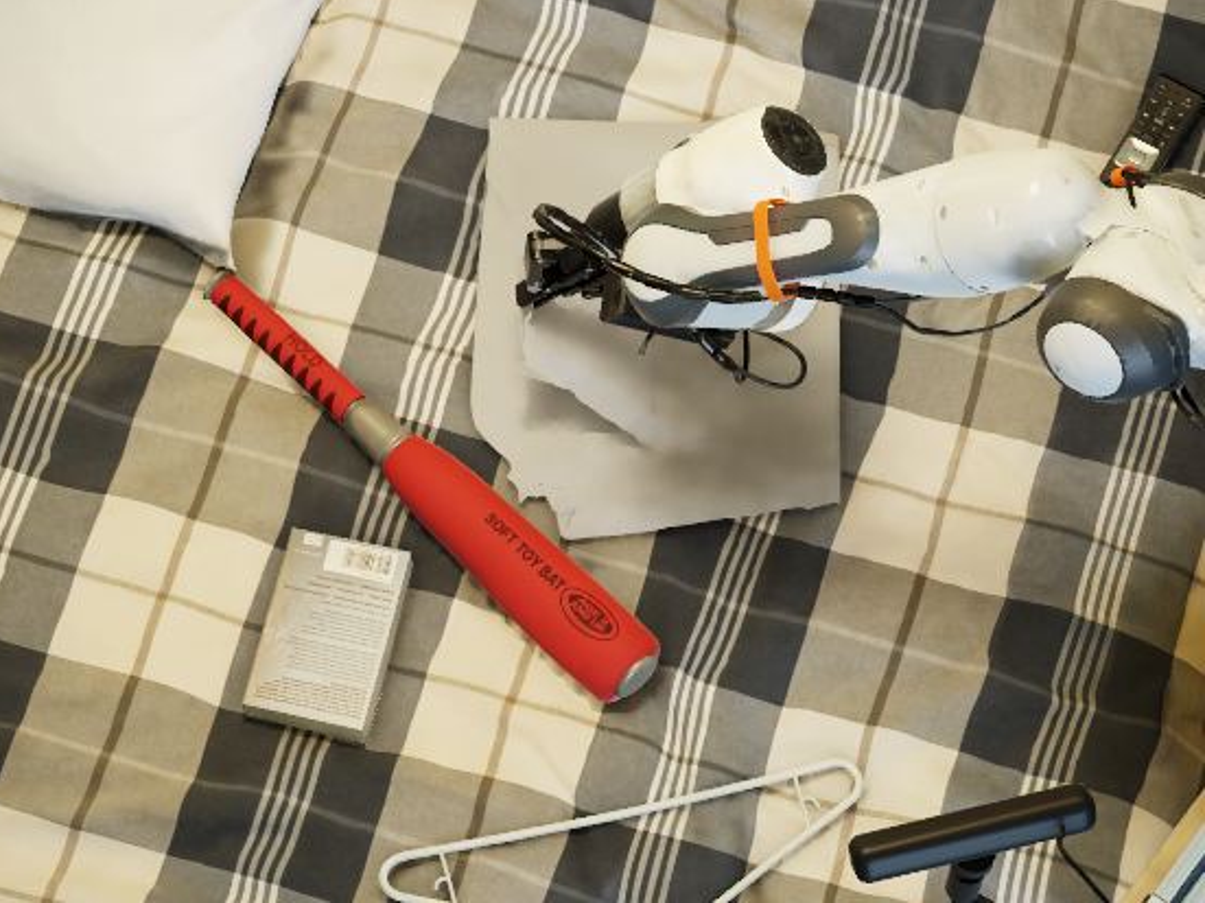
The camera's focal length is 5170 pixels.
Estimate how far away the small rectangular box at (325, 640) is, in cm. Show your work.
True size ~ 17.5 cm
Edges: (304, 727), (350, 540)
Size in the image = sqrt((350 - 304)**2 + (727 - 540)**2) = 193 px
Distance = focal length * true size / size in the image = 5170 * 17.5 / 193 = 468.8 cm
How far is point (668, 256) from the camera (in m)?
4.169
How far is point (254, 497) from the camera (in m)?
4.502
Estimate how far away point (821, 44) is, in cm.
473.6
